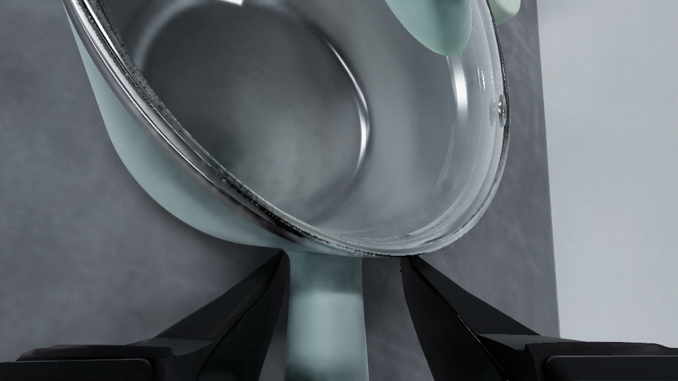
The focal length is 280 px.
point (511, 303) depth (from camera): 295 mm.
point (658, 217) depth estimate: 321 mm.
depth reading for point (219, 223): 85 mm.
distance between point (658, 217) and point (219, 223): 465 mm.
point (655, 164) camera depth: 335 mm.
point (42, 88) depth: 109 mm.
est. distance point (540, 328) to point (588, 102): 326 mm.
